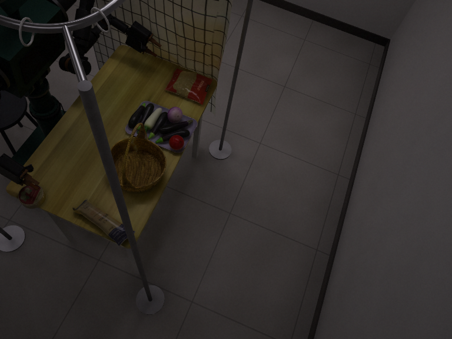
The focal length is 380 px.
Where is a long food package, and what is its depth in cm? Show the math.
Location: (87, 210)
Opposite edges: (81, 204), (126, 239)
Size in the image = √((126 − 81)² + (239 − 204)²) = 57 px
Real size ≈ 24.0 cm
Distance = focal length × real size ÷ size in the image = 380 × 24.0 ÷ 57 = 160.0 cm
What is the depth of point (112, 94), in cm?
190.5
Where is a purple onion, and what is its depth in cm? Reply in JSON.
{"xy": [173, 117], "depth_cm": 181.3}
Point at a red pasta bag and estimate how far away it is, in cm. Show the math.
Location: (189, 88)
Opposite edges: (171, 78), (207, 92)
Size in the image = √((207 − 171)² + (92 − 78)²) = 39 px
Real size ≈ 19.9 cm
Distance = focal length × real size ÷ size in the image = 380 × 19.9 ÷ 39 = 193.9 cm
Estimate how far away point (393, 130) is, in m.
2.207
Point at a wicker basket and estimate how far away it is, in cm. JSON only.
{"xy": [150, 162], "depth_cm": 173.3}
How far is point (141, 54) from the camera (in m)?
2.055
